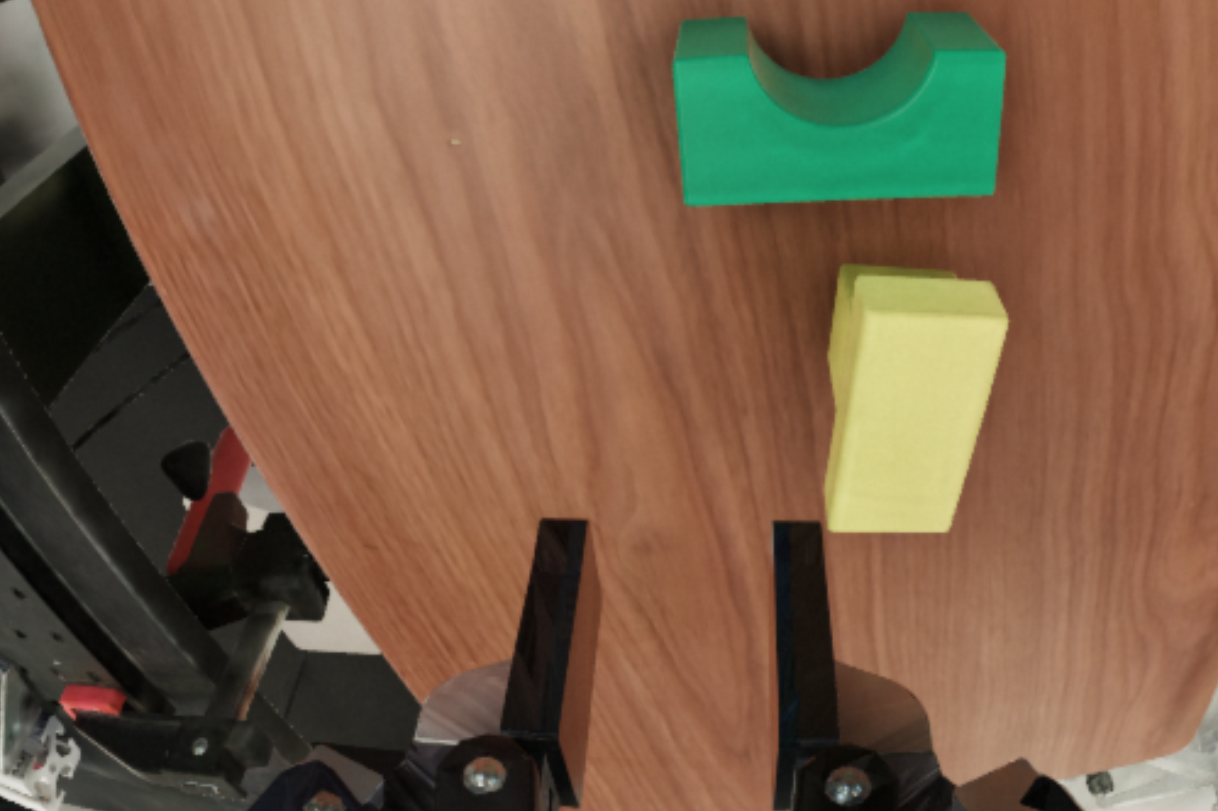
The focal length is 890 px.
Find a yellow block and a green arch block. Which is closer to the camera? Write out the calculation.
Yellow block: pixel (916, 482), depth ≈ 18.9 cm
Green arch block: pixel (948, 59), depth ≈ 15.3 cm
Compare the depths: 15.3 < 18.9
Answer: green arch block
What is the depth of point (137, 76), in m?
0.180
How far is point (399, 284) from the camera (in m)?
0.215
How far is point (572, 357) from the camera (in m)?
0.227
